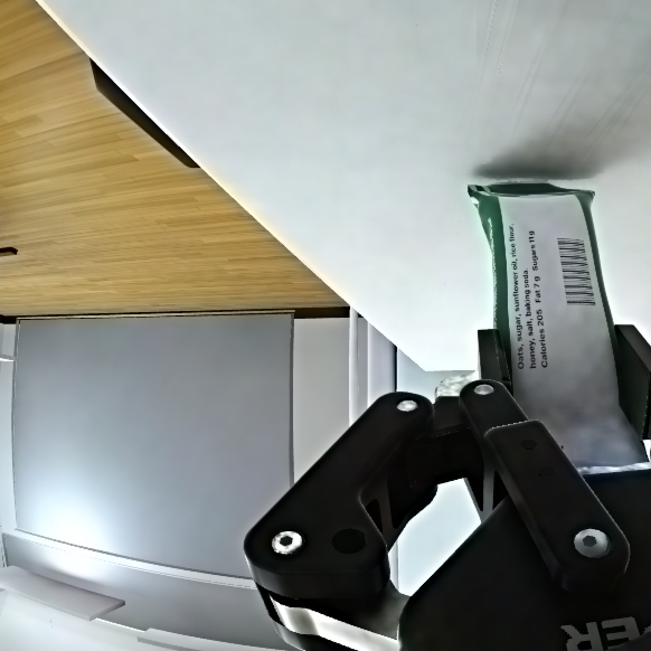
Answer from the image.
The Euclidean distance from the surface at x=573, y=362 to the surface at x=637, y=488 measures 0.066 m.
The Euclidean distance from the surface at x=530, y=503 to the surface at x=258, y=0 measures 0.128 m.
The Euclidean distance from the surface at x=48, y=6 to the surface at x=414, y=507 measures 0.160 m.
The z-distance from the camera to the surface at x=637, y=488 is 0.081 m.
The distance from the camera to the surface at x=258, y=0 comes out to 0.116 m.
